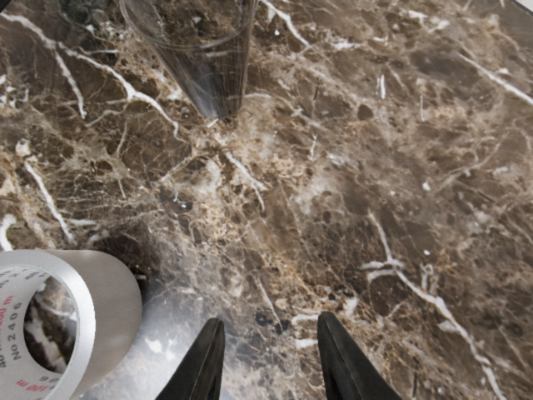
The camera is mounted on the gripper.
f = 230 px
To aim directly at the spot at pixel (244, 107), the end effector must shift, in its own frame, up.
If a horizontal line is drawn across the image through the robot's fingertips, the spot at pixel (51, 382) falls below it.
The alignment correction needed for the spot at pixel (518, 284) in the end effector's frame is 202 mm to the right and 52 mm down.
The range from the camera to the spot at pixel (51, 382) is 150 mm.
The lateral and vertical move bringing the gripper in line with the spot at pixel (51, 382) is 143 mm to the left and 85 mm down.
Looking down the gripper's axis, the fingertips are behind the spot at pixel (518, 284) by 71 mm.
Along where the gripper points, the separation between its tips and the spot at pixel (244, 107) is 167 mm.
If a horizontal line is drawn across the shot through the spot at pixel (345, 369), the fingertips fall above it.
